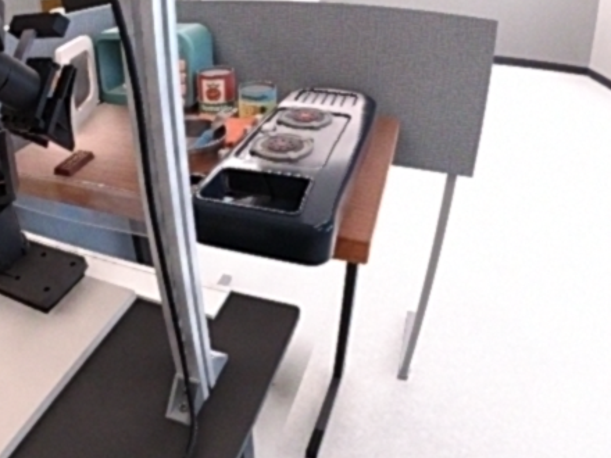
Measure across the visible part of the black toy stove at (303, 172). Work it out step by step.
True size ≈ 18.1 cm
Opposite edges: (218, 155), (355, 184)
Apparent size = √((355 - 218)² + (184 - 155)²) = 140 px
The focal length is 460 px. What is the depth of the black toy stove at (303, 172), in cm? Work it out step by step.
Distance from the camera = focal length × true size / apparent size = 460 × 18.1 / 140 = 59.5 cm
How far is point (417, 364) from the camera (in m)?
1.183
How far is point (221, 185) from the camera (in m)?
0.539
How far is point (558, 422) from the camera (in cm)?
94.9
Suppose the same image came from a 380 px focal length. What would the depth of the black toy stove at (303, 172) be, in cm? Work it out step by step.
Distance from the camera = focal length × true size / apparent size = 380 × 18.1 / 140 = 49.1 cm
